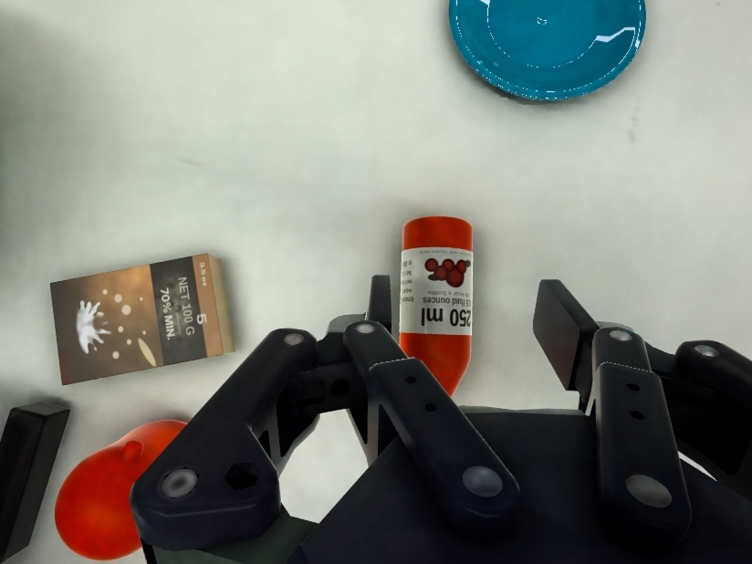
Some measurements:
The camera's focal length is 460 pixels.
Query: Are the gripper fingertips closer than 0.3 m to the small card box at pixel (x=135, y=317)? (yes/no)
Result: yes
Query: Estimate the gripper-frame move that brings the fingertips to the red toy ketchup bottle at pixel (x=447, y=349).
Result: 0.001 m left; 0.033 m down; 0.015 m forward
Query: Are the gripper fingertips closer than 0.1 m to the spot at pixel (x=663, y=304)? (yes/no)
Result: no
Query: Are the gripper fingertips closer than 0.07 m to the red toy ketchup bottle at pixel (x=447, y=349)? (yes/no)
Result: yes
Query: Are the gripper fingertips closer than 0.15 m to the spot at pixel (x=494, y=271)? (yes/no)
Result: yes
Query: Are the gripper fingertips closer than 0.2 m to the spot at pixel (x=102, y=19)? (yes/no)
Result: no
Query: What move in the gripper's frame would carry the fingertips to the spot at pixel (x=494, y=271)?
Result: 0.027 m right; 0.016 m down; 0.064 m forward
